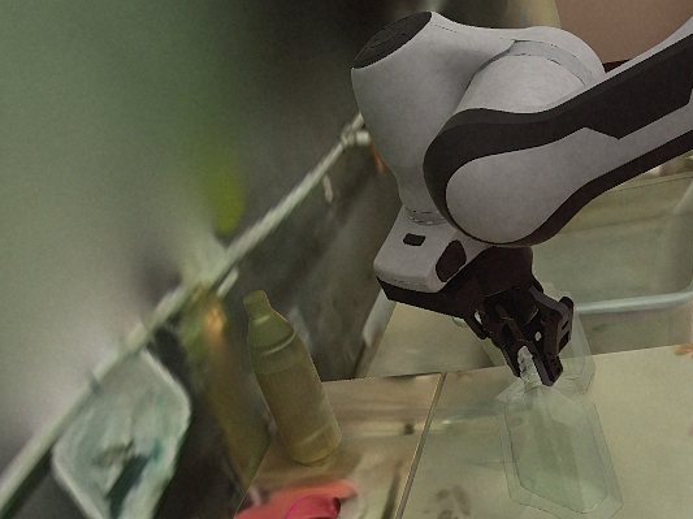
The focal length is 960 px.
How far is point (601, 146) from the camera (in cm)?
56.8
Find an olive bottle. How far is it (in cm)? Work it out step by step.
Pixel: (290, 412)
Edges: (265, 398), (318, 375)
Apparent size = sqrt((318 - 265)^2 + (398 - 375)^2) = 58 px
True size ≈ 7.0 cm
Distance = focal length * true size / apparent size = 960 * 7.0 / 58 = 115.9 cm
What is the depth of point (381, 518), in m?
1.11
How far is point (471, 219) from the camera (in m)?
0.61
